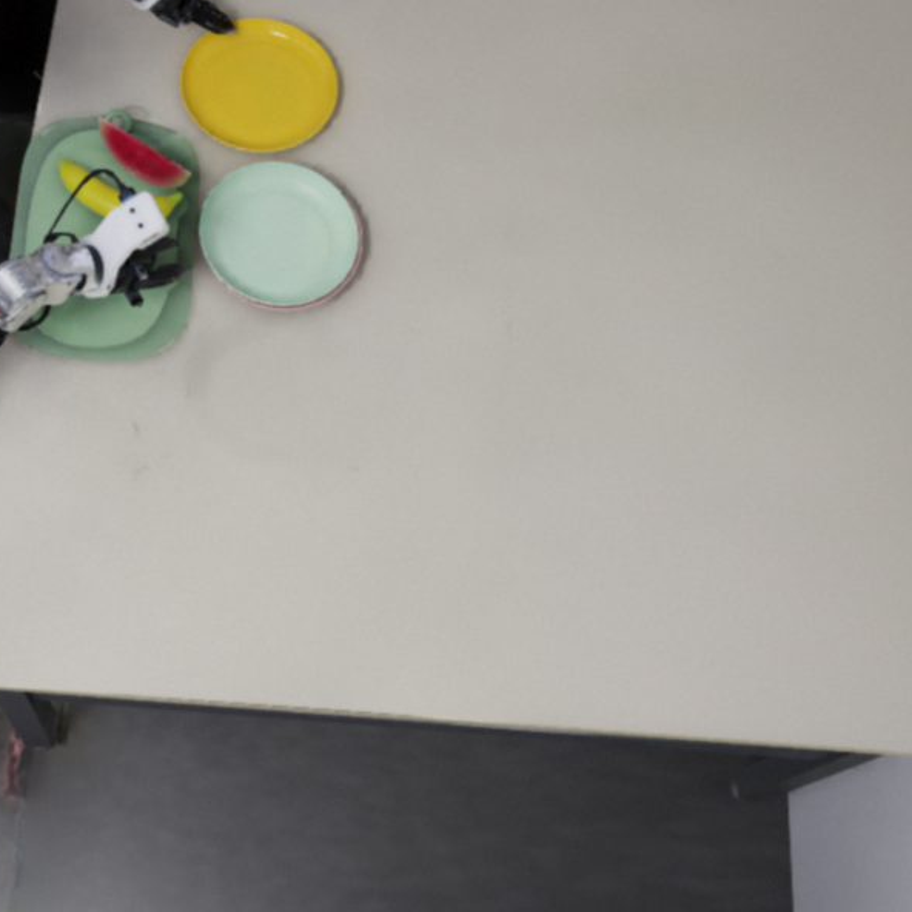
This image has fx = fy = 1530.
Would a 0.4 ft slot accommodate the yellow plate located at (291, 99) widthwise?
Nope.

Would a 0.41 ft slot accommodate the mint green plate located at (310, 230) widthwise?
Nope.

